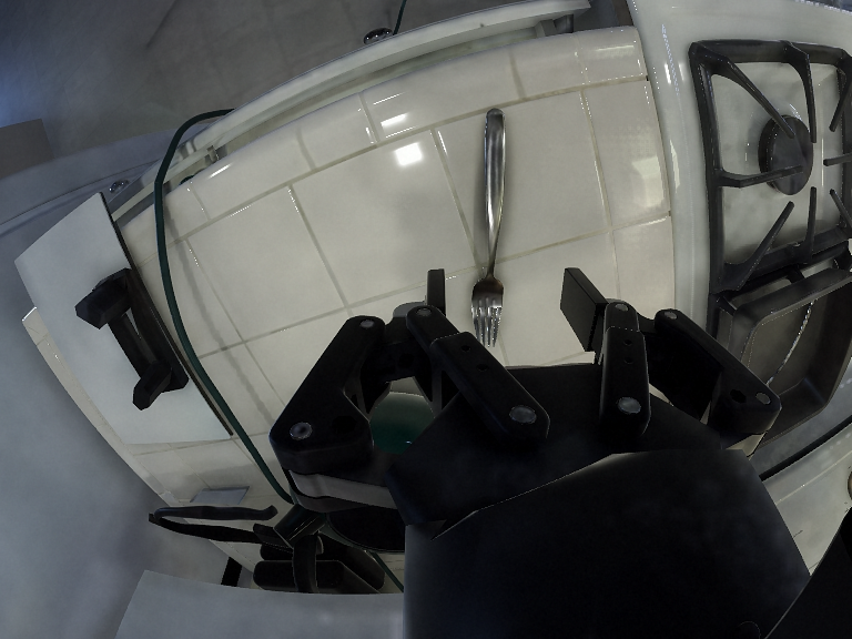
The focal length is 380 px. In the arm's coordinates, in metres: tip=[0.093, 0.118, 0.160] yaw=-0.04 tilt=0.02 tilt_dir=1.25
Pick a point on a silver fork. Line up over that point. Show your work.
Silver fork: pixel (485, 294)
Going straight down, the gripper lands at: (476, 219)
Gap right in the picture ≈ 0.008 m
Gap up in the picture ≈ -0.060 m
Picture right, in the arm's axes = (cos(yaw), sin(yaw)) = (cos(-0.04), sin(-0.04)) = (0.999, -0.040)
Picture up, in the arm's axes = (-sin(yaw), cos(yaw)) = (0.040, 0.999)
Move = gap right * picture right + gap up * picture up = 0.008 * (0.999, -0.040) + (-0.060) * (0.040, 0.999) = (0.006, -0.060) m
New position = tip + move = (0.093, 0.118) + (0.006, -0.060) = (0.099, 0.058) m
Distance to move = sqrt(0.006^2 + (-0.060)^2) = 0.060 m
Already lined up (within 0.02 m)? 0.060 >= 0.02, so no
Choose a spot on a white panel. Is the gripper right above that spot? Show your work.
White panel: pixel (130, 375)
Going straight down, the gripper lands at: (476, 219)
Gap right in the picture ≈ -0.379 m
Gap up in the picture ≈ -0.140 m
Picture right, in the arm's axes = (cos(yaw), sin(yaw)) = (cos(-0.04), sin(-0.04)) = (0.999, -0.040)
Picture up, in the arm's axes = (-sin(yaw), cos(yaw)) = (0.040, 0.999)
Move = gap right * picture right + gap up * picture up = -0.379 * (0.999, -0.040) + (-0.140) * (0.040, 0.999) = (-0.384, -0.125) m
New position = tip + move = (0.093, 0.118) + (-0.384, -0.125) = (-0.291, -0.007) m
Distance to move = sqrt((-0.384)^2 + (-0.125)^2) = 0.404 m
Lined up (within 0.02 m)? 0.404 >= 0.02, so no
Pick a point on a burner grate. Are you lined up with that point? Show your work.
Burner grate: pixel (731, 50)
Going straight down, the gripper lands at: (476, 219)
Gap right in the picture ≈ 0.217 m
Gap up in the picture ≈ 0.162 m
Picture right, in the arm's axes = (cos(yaw), sin(yaw)) = (cos(-0.04), sin(-0.04)) = (0.999, -0.040)
Picture up, in the arm's axes = (-sin(yaw), cos(yaw)) = (0.040, 0.999)
Move = gap right * picture right + gap up * picture up = 0.217 * (0.999, -0.040) + 0.162 * (0.040, 0.999) = (0.223, 0.153) m
New position = tip + move = (0.093, 0.118) + (0.223, 0.153) = (0.316, 0.271) m
Distance to move = sqrt(0.223^2 + 0.153^2) = 0.270 m
Lined up (within 0.02 m)? 0.270 >= 0.02, so no
